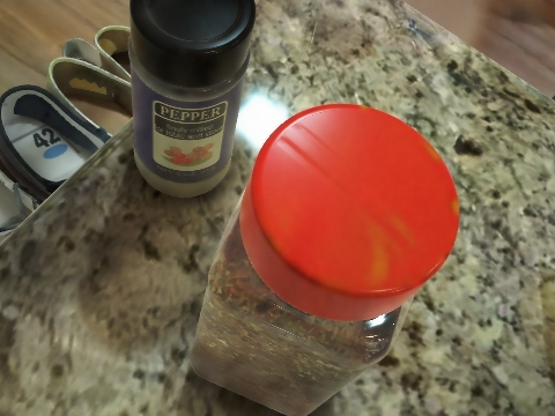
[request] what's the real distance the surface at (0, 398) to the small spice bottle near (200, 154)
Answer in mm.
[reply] 128
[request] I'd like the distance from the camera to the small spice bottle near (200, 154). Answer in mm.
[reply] 295
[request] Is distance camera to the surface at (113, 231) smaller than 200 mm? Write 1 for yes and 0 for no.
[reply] 0
